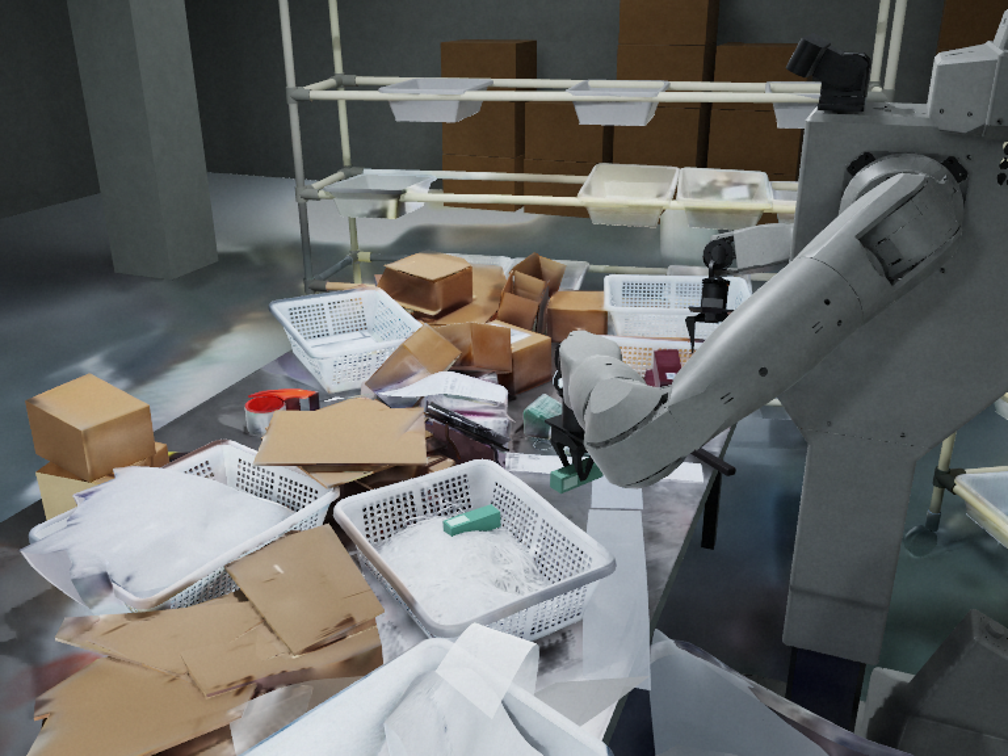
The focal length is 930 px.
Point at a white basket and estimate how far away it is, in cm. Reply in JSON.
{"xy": [680, 315], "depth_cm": 244.2}
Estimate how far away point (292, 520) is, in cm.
150.2
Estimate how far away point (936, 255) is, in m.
1.110
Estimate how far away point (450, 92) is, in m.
3.132
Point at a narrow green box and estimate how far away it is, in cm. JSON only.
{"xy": [558, 482], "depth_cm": 157.6}
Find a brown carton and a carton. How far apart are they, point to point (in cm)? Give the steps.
Brown carton: at (479, 339), depth ≈ 209.6 cm
Carton: at (84, 416), depth ≈ 161.1 cm
Offset in the image plane ≈ 68.9 cm
Depth offset = 209.6 - 161.1 = 48.5 cm
Distance = √(offset in the image plane² + depth offset²) = √(68.9² + 48.5²) = 84.3 cm
